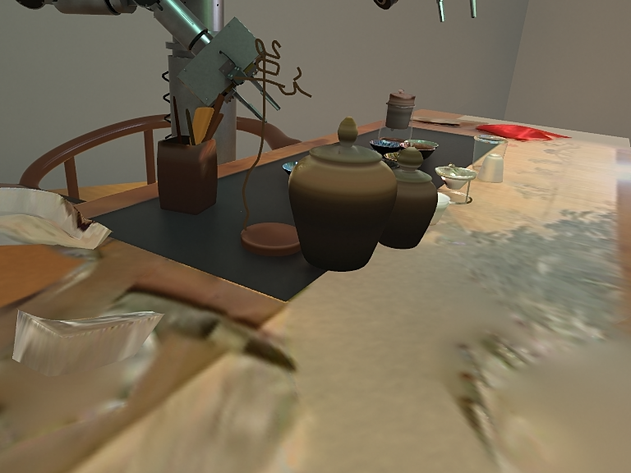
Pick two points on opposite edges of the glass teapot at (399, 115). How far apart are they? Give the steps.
Real size ≈ 7.7 cm
Edges: (384, 113), (413, 117)
Apparent size = √((413 − 384)² + (117 − 113)²) = 29 px
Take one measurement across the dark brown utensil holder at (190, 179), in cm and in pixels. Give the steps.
Real size ≈ 12.4 cm
Edges: (187, 135), (187, 214)
Apparent size = 214 − 135 = 79 px
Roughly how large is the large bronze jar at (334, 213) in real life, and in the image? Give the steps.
Real size ≈ 11.3 cm
Edges: (291, 210), (388, 219)
Apparent size = √((388 − 291)² + (219 − 210)²) = 97 px
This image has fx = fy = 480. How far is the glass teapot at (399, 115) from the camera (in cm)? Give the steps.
Depth = focal length × real size ÷ apparent size = 480 × 7.7 ÷ 29 = 127.4 cm
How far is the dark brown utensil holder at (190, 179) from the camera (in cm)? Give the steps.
Depth = focal length × real size ÷ apparent size = 480 × 12.4 ÷ 79 = 75.3 cm
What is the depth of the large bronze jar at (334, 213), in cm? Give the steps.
Depth = focal length × real size ÷ apparent size = 480 × 11.3 ÷ 97 = 55.9 cm
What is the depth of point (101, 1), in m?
0.854
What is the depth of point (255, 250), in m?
0.615
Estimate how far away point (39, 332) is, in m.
0.387
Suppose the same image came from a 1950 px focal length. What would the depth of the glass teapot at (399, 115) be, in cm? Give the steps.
Depth = focal length × real size ÷ apparent size = 1950 × 7.7 ÷ 29 = 517.8 cm
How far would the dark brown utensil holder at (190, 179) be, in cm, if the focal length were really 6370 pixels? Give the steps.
Depth = focal length × real size ÷ apparent size = 6370 × 12.4 ÷ 79 = 999.8 cm
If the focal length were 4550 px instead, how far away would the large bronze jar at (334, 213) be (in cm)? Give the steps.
Depth = focal length × real size ÷ apparent size = 4550 × 11.3 ÷ 97 = 530.1 cm
